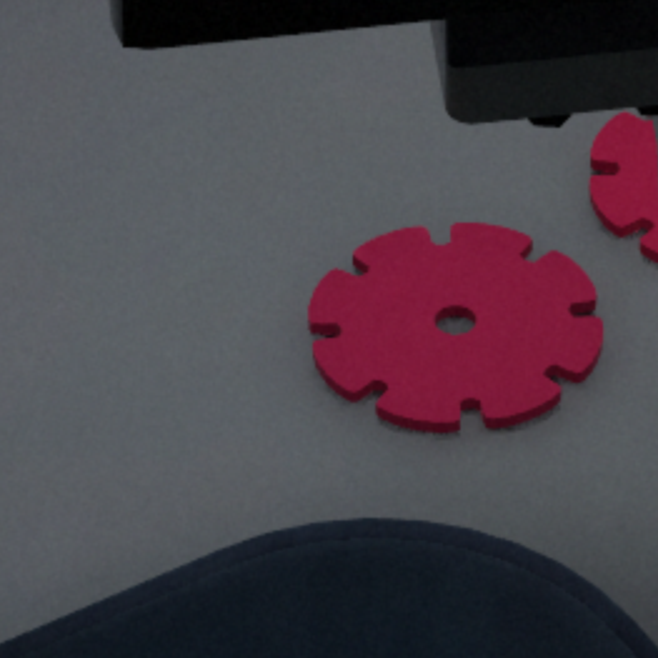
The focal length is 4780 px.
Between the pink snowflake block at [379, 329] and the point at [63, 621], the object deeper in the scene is the pink snowflake block at [379, 329].
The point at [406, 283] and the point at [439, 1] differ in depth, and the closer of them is the point at [439, 1].
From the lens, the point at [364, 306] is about 21 in away.
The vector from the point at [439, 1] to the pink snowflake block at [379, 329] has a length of 8 in.
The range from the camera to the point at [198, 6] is 13 in.
